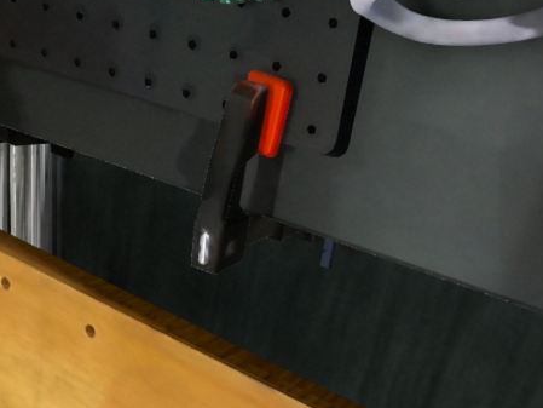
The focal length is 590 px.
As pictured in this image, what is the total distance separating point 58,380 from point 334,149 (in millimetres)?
287

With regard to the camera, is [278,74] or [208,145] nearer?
[278,74]

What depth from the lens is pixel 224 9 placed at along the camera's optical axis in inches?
12.25

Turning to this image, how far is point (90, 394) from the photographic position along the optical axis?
432mm

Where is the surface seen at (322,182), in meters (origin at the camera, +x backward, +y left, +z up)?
(-0.313, -0.027, 0.011)

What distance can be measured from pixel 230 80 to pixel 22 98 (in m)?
0.164

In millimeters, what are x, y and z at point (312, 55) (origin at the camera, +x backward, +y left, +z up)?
(-292, -21, 72)

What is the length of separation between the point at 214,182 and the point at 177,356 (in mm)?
145

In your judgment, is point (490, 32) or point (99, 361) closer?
point (490, 32)

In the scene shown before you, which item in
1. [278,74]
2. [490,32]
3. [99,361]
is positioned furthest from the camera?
[99,361]

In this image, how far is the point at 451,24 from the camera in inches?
10.20

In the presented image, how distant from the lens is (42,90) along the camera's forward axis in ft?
1.304

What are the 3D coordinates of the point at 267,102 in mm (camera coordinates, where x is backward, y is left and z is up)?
(-299, 1, 50)

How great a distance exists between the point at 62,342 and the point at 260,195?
0.204 metres

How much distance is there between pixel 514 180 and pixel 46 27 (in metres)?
0.279

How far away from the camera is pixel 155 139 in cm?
36.2

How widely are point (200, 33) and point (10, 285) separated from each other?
248 millimetres

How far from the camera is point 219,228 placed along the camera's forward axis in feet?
0.974

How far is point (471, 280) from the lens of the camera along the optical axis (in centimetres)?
28.1

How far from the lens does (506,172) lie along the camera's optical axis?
0.265m

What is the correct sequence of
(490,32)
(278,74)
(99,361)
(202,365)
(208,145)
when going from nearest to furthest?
(490,32), (278,74), (208,145), (202,365), (99,361)

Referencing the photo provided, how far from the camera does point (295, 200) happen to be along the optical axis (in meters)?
0.322

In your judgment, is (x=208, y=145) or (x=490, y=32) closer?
(x=490, y=32)
